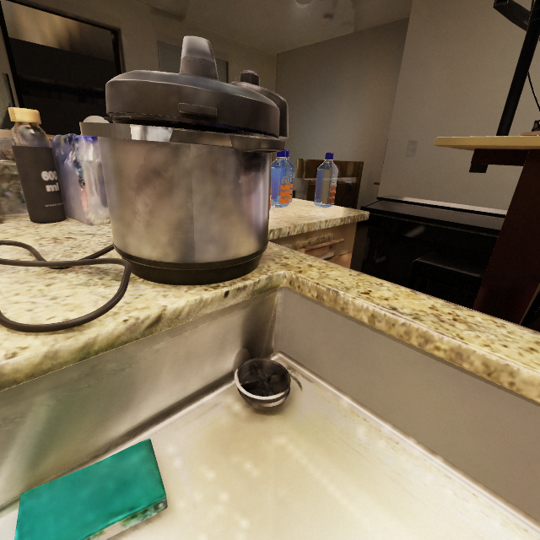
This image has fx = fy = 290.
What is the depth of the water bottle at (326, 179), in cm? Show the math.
Actual span ≈ 16.4 cm
Endpoints: (323, 207), (329, 159)
Span in pixels = √((329 − 323)² + (207 − 159)²) = 48 px
Depth = focal length × actual span / span in pixels = 290 × 16.4 / 48 = 99.1 cm
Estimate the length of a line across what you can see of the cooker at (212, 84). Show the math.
Actual span ≈ 17.8 cm
Endpoints: (124, 72), (275, 93)
Span in pixels = √((275 − 124)² + (93 − 72)²) = 152 px
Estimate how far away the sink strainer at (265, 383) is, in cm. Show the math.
Actual span ≈ 7.5 cm
Endpoints: (235, 383), (290, 383)
Span in pixels = 290 − 235 = 55 px
Depth = focal length × actual span / span in pixels = 290 × 7.5 / 55 = 39.5 cm
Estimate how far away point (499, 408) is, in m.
0.285
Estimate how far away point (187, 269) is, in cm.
36.8
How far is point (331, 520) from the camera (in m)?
0.284
